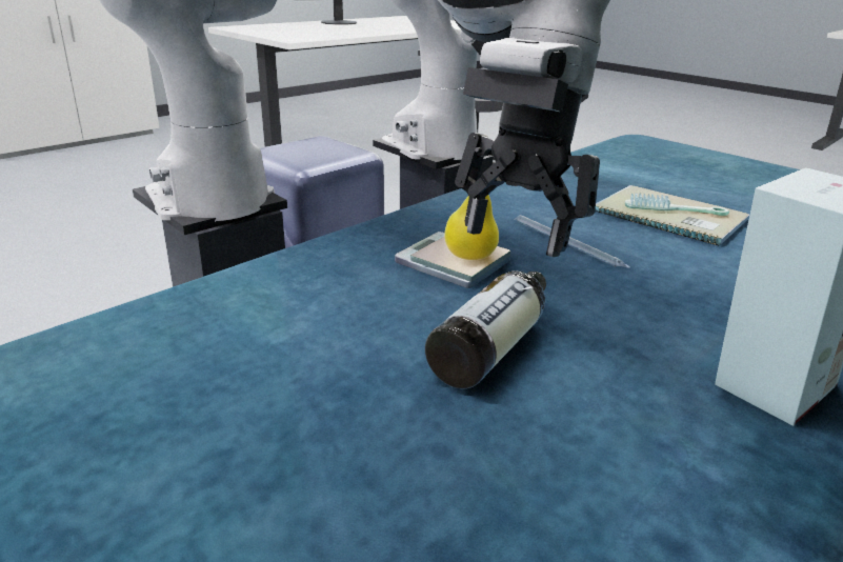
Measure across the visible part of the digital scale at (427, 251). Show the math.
Real size ≈ 12.9 cm
Opposite edges: (407, 248), (495, 270)
Size in the image = √((495 - 407)² + (270 - 248)²) = 91 px
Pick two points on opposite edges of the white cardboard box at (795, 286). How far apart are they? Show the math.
Real size ≈ 22.8 cm
Opposite edges: (759, 408), (830, 173)
Size in the image = √((830 - 759)² + (408 - 173)²) = 245 px
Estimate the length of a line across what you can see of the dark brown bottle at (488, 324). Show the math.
Real size ≈ 6.2 cm
Opposite edges: (467, 303), (511, 347)
Size in the image = √((511 - 467)² + (347 - 303)²) = 62 px
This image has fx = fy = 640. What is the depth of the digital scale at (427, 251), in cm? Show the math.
Distance = focal length · real size / size in the image = 640 · 12.9 / 91 = 90.7 cm
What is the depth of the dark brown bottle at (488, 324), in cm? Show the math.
Distance = focal length · real size / size in the image = 640 · 6.2 / 62 = 64.0 cm
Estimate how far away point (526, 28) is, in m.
0.594
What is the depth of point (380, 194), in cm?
125.2
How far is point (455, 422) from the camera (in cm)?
57.7
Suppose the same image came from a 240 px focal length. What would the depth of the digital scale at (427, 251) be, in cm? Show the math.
Distance = focal length · real size / size in the image = 240 · 12.9 / 91 = 34.0 cm
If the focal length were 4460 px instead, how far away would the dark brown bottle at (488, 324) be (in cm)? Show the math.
Distance = focal length · real size / size in the image = 4460 · 6.2 / 62 = 446.0 cm
